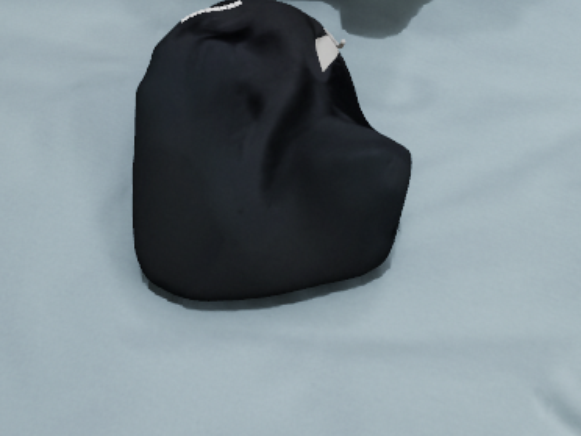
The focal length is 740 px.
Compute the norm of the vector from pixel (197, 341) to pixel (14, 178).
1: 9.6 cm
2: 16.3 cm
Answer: 2
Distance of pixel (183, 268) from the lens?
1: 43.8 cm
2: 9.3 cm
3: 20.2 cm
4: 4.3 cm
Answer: 1
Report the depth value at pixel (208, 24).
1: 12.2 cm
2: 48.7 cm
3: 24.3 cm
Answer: 2
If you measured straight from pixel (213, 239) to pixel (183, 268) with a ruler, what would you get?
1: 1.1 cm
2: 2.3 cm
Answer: 2
